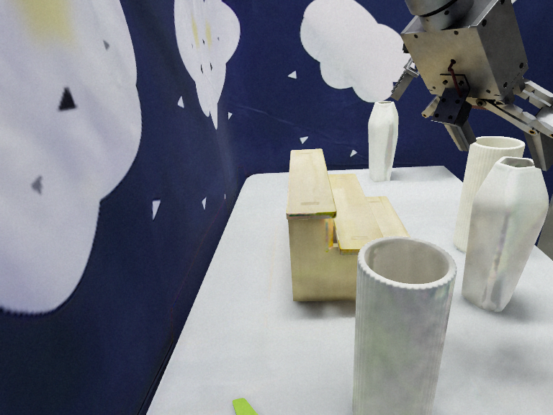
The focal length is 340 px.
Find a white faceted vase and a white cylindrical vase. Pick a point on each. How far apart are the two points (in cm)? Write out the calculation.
White faceted vase: pixel (378, 130), depth ≈ 89.8 cm
White cylindrical vase: pixel (407, 289), depth ≈ 24.6 cm
Gap across the image ≈ 31.8 cm
Depth gap = 89.8 - 24.6 = 65.2 cm
Straight-line distance = √(gap across the image² + depth gap²) = √(31.8² + 65.2²) = 72.5 cm
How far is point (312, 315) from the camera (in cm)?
50.8
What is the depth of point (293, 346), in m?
0.459
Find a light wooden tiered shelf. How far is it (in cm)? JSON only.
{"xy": [307, 196], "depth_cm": 49.2}
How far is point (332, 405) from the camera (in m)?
0.379
